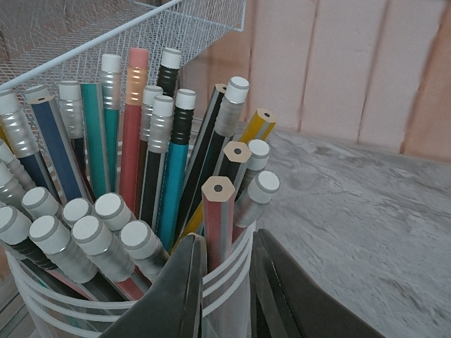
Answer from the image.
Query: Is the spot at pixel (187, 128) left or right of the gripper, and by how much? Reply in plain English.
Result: The lateral move that lines the hand up with the spot at pixel (187, 128) is 12 mm left.
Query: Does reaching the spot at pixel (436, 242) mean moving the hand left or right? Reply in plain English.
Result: To grasp the spot at pixel (436, 242), the jaws have to slide right.
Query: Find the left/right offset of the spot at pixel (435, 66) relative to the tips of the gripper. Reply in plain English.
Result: The lateral move that lines the hand up with the spot at pixel (435, 66) is 227 mm right.
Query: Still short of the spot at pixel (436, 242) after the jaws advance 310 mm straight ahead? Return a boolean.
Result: False
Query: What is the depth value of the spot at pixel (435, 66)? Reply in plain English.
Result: Relative to the camera, the spot at pixel (435, 66) sits at a depth of 407 mm.
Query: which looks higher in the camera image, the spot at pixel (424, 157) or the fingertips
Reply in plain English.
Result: In the camera image, the spot at pixel (424, 157) appears higher than the fingertips.
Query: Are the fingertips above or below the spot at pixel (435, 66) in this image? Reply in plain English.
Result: In the image, the fingertips are below the spot at pixel (435, 66).
